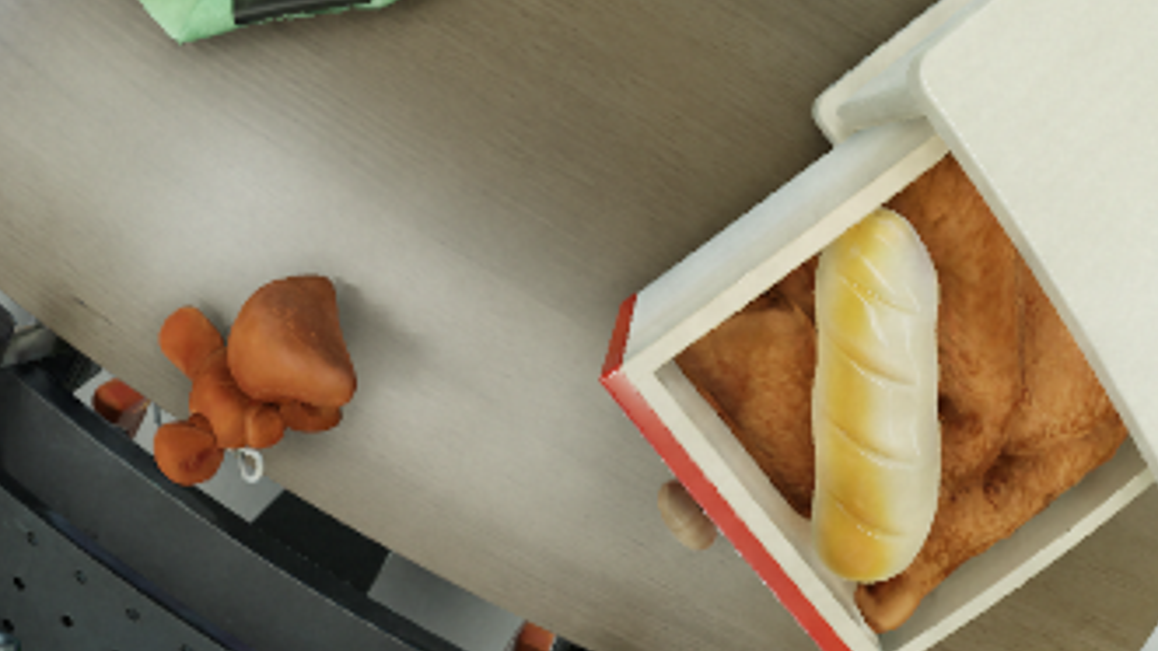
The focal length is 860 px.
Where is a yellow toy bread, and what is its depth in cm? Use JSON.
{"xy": [872, 341], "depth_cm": 19.0}
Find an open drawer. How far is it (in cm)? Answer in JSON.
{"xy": [781, 537], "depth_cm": 20.0}
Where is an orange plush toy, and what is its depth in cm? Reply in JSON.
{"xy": [306, 390], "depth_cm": 23.6}
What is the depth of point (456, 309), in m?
0.279
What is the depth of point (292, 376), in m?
0.233
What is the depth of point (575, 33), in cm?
27.2
